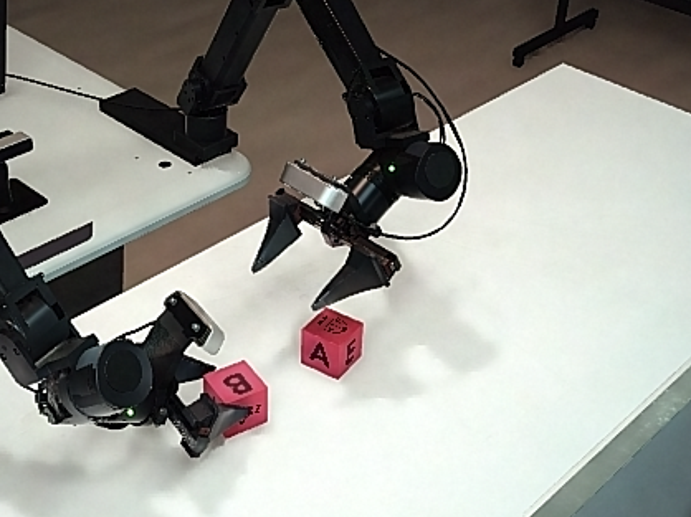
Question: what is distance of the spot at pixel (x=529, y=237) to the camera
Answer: 1.465 m

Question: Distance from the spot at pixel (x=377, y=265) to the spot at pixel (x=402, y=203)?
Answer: 0.417 m

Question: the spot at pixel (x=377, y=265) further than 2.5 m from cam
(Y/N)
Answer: N

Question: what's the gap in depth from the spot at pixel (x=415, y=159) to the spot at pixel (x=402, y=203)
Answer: 0.400 m

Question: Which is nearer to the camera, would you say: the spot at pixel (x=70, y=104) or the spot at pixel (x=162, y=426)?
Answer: The spot at pixel (x=162, y=426)

